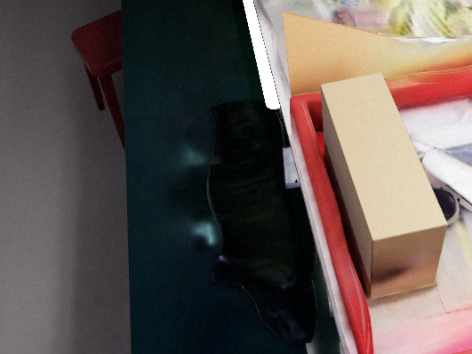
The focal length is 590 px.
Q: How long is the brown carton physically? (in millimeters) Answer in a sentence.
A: The actual length of the brown carton is close to 222 mm.
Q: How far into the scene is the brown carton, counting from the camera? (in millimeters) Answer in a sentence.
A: The range from the camera to the brown carton is 504 mm.
